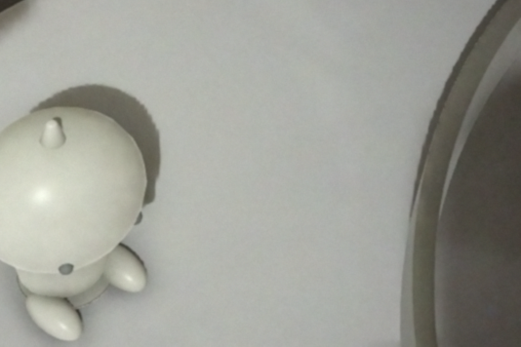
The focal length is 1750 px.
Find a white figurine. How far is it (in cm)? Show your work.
Position in the image: (56, 186)
Edges: (1, 259), (143, 163)
Size in pixels = sqrt((143 - 1)^2 + (259 - 163)^2) = 171 px
Real size ≈ 4.6 cm
Distance from the camera = focal length * real size / size in pixels = 1750 * 4.6 / 171 = 47.1 cm
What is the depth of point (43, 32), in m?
0.563
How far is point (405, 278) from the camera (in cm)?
49.6
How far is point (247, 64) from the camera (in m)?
0.556
